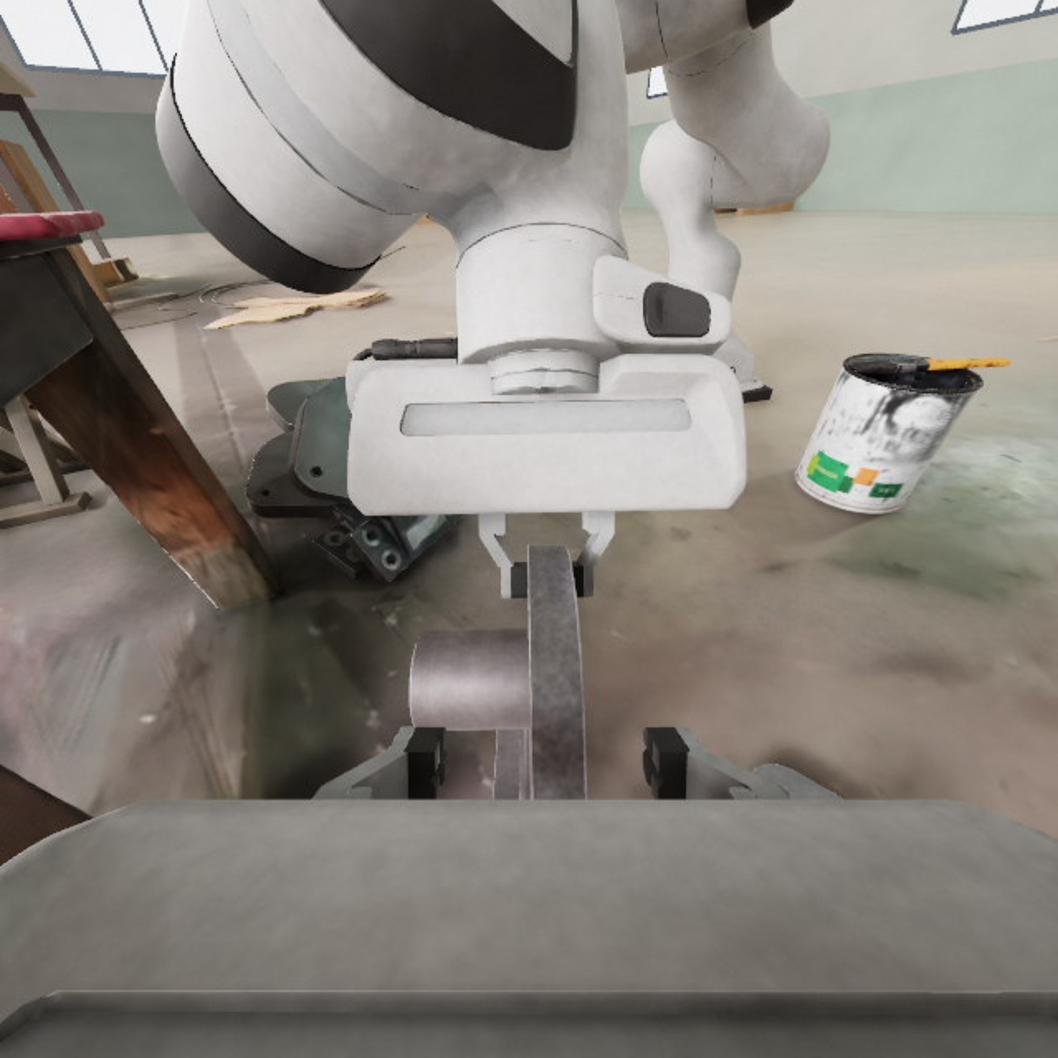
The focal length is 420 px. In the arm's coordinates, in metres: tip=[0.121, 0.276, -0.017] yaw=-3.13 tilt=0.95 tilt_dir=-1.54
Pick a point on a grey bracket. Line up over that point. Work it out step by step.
Grey bracket: at (481, 668)
Where the gripper would land: (544, 754)
Offset right in the picture ~ -0.028 m
Offset up in the picture ~ 0.047 m
Picture right, in the arm's axes = (cos(yaw), sin(yaw)) = (cos(-3.13), sin(-3.13)) = (-1.000, -0.012)
Picture up, in the arm's axes = (-sin(yaw), cos(yaw)) = (0.012, -1.000)
Move = offset right * picture right + offset up * picture up = -0.028 * (-1.000, -0.012) + 0.047 * (0.012, -1.000) = (0.029, -0.047) m
Target = tip + move = (0.121, 0.276) + (0.029, -0.047) = (0.150, 0.229) m
Length of the move = sqrt(0.029**2 + (-0.047)**2) = 0.055 m
Lined up before the move (within 0.02 m)? 0.055 >= 0.02, so no
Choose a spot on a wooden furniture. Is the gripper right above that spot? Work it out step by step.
Wooden furniture: at (50, 354)
Where the gripper would land: (544, 754)
Offset right in the picture ~ -0.249 m
Offset up in the picture ~ 0.158 m
Picture right, in the arm's axes = (cos(yaw), sin(yaw)) = (cos(-3.13), sin(-3.13)) = (-1.000, -0.012)
Picture up, in the arm's axes = (-sin(yaw), cos(yaw)) = (0.012, -1.000)
Move = offset right * picture right + offset up * picture up = -0.249 * (-1.000, -0.012) + 0.158 * (0.012, -1.000) = (0.251, -0.155) m
Target = tip + move = (0.121, 0.276) + (0.251, -0.155) = (0.372, 0.121) m
Length of the move = sqrt(0.251**2 + (-0.155)**2) = 0.295 m
Lined up (within 0.02 m)? 0.295 >= 0.02, so no
